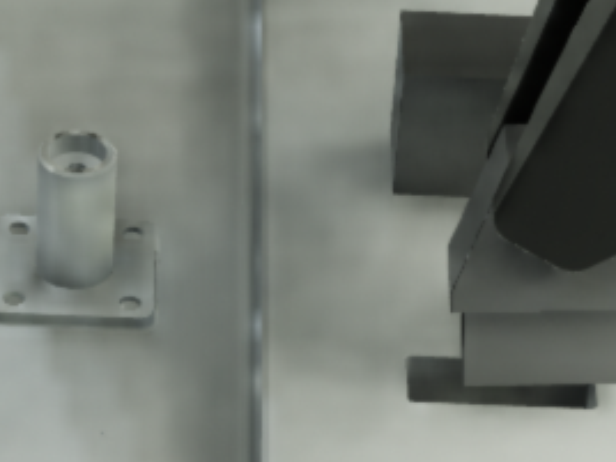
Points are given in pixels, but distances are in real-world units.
* **point x=198, y=164 distance from point x=224, y=19:** 2.9 cm
* **line length point x=247, y=201 to point x=12, y=77:** 3.5 cm
* **camera-to-point x=12, y=77 distance:** 49.8 cm
* **camera depth of point x=198, y=164:** 48.6 cm
* **point x=106, y=210 camera range:** 45.9 cm
